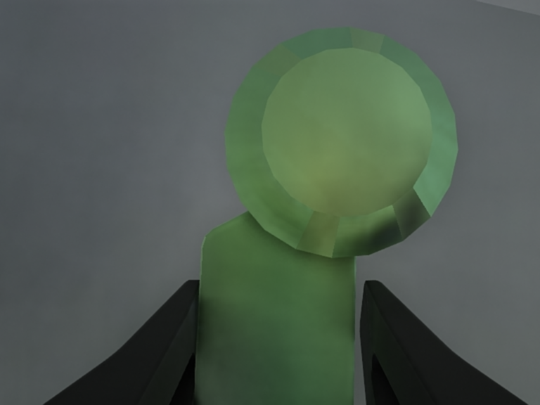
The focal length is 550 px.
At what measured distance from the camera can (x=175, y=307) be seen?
0.317ft

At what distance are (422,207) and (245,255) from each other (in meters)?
0.034

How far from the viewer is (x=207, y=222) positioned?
170mm

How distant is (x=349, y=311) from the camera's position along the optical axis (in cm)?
10.3

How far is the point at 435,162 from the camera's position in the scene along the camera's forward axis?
9.2 centimetres

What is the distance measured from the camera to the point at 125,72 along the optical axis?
0.585 feet

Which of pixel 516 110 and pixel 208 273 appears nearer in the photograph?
pixel 208 273

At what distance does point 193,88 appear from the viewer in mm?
177

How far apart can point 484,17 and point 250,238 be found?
0.124m

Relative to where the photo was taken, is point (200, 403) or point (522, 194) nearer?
point (200, 403)

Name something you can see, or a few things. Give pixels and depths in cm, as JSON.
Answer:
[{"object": "green brush", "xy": [328, 155], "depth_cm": 8.9}]

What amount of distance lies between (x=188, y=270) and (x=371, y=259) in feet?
0.182

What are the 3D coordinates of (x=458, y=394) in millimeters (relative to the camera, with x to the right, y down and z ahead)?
(23, 24, 69)

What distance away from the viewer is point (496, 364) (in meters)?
0.162

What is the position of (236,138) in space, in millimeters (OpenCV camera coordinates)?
(-6, -11, 97)

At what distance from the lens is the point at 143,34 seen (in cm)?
18.0

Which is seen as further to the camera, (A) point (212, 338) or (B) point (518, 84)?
(B) point (518, 84)
